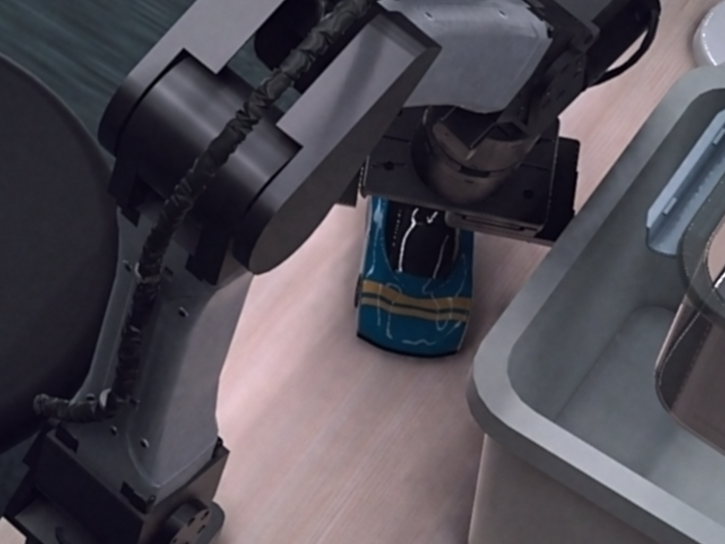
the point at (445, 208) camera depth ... 1.9 metres
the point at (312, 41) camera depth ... 1.5 metres
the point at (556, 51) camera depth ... 1.7 metres
